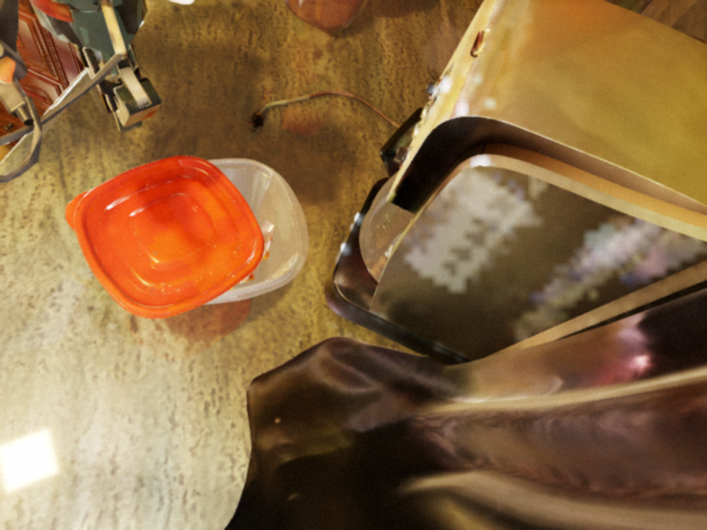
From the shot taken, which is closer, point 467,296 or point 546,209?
point 546,209

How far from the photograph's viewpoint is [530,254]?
35.7cm

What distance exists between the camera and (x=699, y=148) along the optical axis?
1.007 ft

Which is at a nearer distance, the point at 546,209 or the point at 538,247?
the point at 546,209

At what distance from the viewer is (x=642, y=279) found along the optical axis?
0.334 meters

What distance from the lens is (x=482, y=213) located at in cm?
33.8

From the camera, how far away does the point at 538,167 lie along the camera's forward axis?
0.296 meters

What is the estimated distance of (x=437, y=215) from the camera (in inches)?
14.15

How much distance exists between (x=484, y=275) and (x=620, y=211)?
130mm

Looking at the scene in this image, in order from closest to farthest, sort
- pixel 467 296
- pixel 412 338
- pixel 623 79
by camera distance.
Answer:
pixel 623 79, pixel 467 296, pixel 412 338

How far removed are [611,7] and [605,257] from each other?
18.4 centimetres

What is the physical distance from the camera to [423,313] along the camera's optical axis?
1.662ft

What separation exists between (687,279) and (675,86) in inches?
5.08

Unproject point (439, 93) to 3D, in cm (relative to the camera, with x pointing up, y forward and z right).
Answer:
(12.9, 36.6, 6.5)

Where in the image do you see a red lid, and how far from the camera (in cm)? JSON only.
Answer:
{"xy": [202, 238], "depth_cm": 47.9}

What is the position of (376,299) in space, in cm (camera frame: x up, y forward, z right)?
(-3.7, 52.0, 2.5)

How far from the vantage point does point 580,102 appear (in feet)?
1.004

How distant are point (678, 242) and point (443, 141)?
0.155 metres
